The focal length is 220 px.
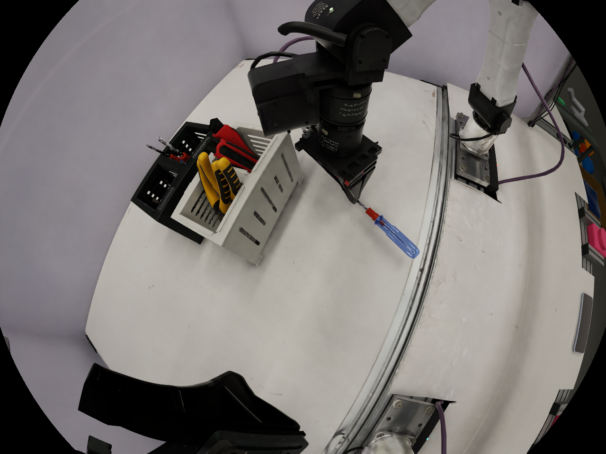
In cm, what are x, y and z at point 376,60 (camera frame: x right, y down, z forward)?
(5.6, -12.8, 12.8)

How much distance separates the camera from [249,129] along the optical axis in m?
0.321

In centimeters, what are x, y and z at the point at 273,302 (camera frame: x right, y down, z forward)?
(-4.9, 12.7, 35.0)

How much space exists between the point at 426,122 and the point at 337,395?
1.962ft

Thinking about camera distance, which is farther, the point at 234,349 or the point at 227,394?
the point at 234,349

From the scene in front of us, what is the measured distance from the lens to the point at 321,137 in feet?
0.832

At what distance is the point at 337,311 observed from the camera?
1.084ft

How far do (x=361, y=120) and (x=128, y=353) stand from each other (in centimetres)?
65.3

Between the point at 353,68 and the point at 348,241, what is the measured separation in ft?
0.909

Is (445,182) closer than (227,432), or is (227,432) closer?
(227,432)

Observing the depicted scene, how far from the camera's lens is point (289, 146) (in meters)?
0.324

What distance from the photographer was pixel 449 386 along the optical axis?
24.7 centimetres

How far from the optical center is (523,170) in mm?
347

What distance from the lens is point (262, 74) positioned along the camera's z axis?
16.0cm

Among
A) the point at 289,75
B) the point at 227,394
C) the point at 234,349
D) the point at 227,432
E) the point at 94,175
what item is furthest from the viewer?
the point at 94,175

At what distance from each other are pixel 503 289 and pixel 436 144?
0.346 meters

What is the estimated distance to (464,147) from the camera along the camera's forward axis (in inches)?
13.80
